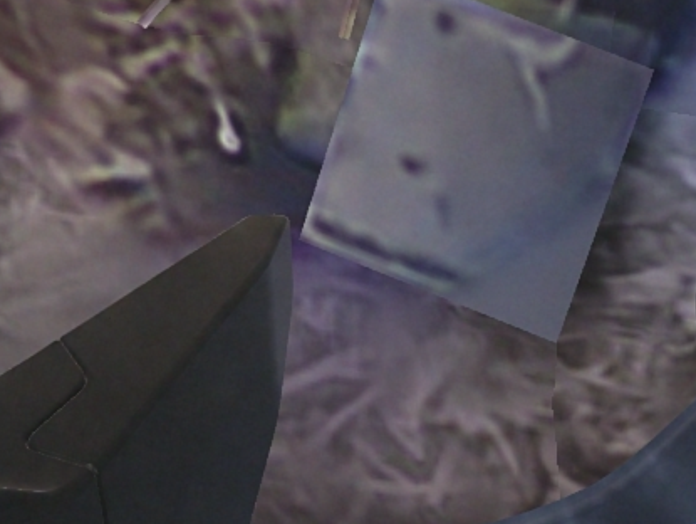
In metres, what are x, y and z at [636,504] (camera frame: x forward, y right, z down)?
(0.345, 0.094, 0.079)

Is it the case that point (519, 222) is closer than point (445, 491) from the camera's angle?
Yes

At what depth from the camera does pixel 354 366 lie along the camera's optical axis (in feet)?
1.321

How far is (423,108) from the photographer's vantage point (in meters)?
0.343

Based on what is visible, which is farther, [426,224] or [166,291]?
[426,224]

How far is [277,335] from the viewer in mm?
102

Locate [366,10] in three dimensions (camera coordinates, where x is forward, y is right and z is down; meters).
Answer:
(0.364, 0.006, -0.086)

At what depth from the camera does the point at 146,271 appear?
15.90 inches

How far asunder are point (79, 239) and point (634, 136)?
206mm

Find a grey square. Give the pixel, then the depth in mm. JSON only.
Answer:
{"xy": [490, 103], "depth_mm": 340}

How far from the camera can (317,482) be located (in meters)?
0.411

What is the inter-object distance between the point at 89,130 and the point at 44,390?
0.342 m

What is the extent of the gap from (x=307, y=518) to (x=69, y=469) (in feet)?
1.204

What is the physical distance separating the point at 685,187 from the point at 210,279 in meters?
0.303

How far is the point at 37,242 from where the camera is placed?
0.402 meters

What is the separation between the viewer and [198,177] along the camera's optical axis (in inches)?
15.79

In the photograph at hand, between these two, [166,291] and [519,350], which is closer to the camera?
[166,291]

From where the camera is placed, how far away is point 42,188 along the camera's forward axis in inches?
15.78
